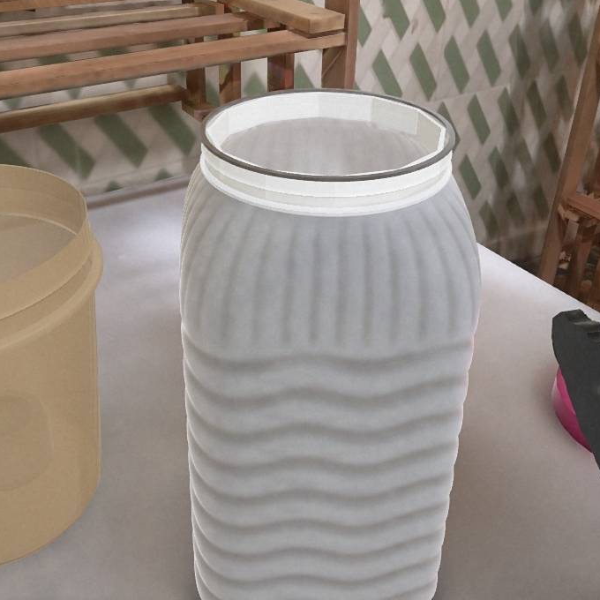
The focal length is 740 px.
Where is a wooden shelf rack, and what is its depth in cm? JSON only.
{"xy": [288, 18], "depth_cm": 58.6}
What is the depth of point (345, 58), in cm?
59.6
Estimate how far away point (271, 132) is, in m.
0.296
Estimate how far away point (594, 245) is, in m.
1.516
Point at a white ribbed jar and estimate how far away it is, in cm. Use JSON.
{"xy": [356, 408], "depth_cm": 24.6}
